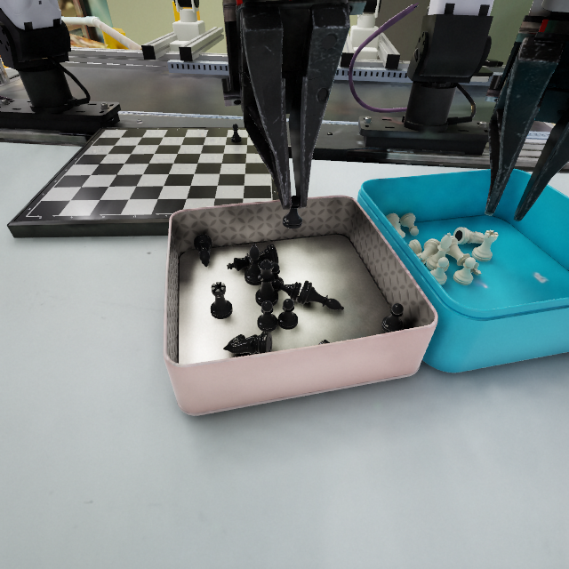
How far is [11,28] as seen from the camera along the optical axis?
1.585ft

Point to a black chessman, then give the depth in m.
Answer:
(204, 242), 0.331 m

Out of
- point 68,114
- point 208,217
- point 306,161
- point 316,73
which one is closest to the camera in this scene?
point 316,73

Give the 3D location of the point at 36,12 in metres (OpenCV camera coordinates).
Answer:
(-0.329, -0.360, 0.472)

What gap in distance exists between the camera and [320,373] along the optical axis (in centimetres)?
22.5

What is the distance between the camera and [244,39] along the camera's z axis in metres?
0.193

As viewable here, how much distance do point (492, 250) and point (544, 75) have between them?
0.185m

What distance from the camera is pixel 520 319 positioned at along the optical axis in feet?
0.741

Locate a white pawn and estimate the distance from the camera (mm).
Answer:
(462, 276), 317 mm

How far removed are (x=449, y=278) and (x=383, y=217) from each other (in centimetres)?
9.0

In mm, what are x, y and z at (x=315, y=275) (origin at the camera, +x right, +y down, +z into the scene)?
(28, -8, 323)

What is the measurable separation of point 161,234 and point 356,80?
0.759 metres

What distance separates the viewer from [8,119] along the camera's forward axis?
0.591 m

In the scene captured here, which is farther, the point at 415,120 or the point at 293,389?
the point at 415,120

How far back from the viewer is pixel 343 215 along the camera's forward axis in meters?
0.356

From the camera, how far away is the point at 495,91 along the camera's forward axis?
281 millimetres

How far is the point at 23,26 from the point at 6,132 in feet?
0.616

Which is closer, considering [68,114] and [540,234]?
[540,234]

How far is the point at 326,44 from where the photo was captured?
7.84 inches
